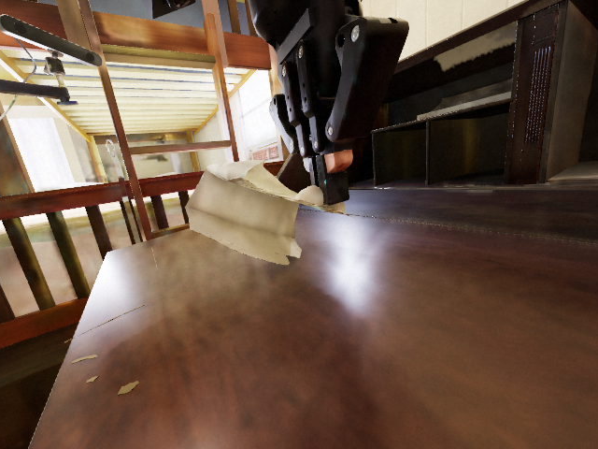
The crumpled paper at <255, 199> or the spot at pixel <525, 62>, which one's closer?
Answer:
The crumpled paper at <255, 199>.
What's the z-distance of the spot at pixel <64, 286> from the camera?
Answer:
70.6 cm.
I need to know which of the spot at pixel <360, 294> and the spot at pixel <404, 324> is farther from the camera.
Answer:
The spot at pixel <360, 294>.
